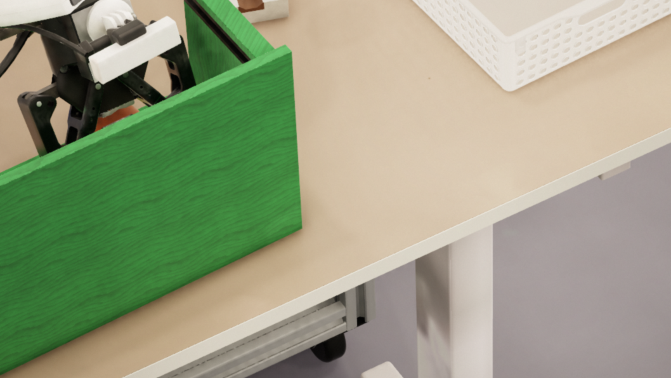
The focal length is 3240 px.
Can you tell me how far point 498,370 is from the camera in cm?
375.3

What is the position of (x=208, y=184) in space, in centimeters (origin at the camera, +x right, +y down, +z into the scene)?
(-10.0, -0.4, 257.3)

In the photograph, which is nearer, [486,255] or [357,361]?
[486,255]

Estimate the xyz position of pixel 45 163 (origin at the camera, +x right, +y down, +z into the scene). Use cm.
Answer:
(-21.9, -1.9, 245.4)

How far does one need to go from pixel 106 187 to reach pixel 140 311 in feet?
0.492

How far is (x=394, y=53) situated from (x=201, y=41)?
238 mm

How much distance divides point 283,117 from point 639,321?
130.5cm

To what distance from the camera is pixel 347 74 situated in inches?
110.32

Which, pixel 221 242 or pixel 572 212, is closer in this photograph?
pixel 221 242

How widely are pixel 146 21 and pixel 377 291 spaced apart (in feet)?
3.433

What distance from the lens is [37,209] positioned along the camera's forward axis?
247.8cm

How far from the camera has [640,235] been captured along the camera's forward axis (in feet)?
12.781

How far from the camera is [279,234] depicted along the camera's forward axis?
2662mm

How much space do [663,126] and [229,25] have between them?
404 millimetres

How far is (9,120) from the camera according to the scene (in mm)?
2777

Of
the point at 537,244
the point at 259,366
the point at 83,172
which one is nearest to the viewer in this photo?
the point at 83,172

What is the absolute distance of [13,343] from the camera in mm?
2558

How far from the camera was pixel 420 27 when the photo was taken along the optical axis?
2.841m

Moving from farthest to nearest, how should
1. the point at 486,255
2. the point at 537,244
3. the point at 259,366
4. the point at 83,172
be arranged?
1. the point at 537,244
2. the point at 259,366
3. the point at 486,255
4. the point at 83,172

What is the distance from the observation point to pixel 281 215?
2648 millimetres

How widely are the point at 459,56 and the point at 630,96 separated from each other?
15.4 centimetres

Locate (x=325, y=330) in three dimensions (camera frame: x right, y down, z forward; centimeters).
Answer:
(-1.1, 16.0, 366.6)

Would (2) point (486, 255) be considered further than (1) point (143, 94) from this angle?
Yes
